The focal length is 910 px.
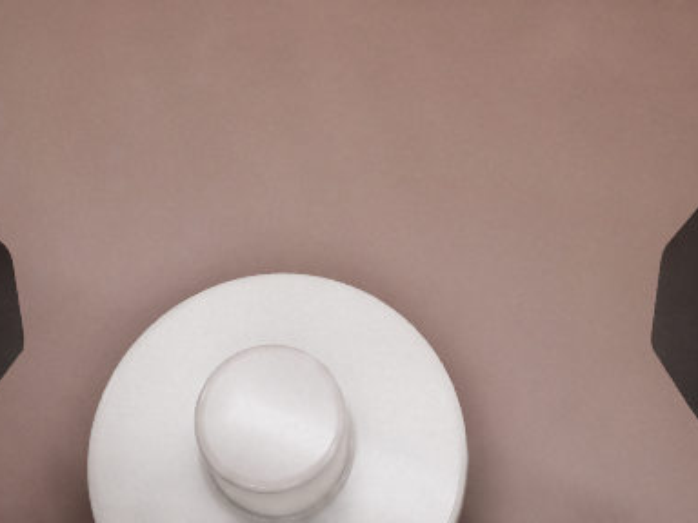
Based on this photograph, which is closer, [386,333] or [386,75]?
[386,333]

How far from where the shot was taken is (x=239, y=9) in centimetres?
18.7

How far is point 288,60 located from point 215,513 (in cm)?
9.0

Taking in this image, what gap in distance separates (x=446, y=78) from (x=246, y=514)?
93 millimetres

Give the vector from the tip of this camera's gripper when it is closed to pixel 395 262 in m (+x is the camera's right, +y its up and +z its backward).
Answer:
(0.010, 0.003, -0.066)

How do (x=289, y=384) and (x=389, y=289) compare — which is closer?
(x=289, y=384)

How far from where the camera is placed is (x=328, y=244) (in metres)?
0.167

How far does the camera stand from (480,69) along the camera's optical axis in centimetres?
18.2

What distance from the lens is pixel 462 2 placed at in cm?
18.9

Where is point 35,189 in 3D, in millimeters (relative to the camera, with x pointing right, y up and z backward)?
(-58, 13, -170)

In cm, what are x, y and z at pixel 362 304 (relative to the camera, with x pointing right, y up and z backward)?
(0.2, -0.7, -15.4)

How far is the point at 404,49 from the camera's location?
184 millimetres

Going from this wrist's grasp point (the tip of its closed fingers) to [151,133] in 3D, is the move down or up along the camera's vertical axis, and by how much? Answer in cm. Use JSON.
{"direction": "up", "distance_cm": 2.8}

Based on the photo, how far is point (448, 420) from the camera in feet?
0.479

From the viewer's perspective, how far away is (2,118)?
176 mm

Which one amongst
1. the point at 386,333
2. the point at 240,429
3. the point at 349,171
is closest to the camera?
the point at 240,429

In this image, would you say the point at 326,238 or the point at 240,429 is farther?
the point at 326,238

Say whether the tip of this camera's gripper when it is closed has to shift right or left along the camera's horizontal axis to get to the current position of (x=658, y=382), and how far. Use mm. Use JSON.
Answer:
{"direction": "right", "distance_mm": 55}

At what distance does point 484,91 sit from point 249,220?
0.053m

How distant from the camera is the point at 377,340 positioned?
15.1 cm

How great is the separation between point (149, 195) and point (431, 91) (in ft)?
0.191

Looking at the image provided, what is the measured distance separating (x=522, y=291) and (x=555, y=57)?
5.2 centimetres

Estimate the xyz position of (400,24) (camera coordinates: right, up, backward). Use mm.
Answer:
(11, 48, -187)

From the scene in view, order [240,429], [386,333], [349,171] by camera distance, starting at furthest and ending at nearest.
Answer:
[349,171] > [386,333] > [240,429]

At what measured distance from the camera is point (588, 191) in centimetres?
17.1

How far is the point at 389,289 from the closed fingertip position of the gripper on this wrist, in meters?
0.064

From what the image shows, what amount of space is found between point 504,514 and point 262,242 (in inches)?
2.50
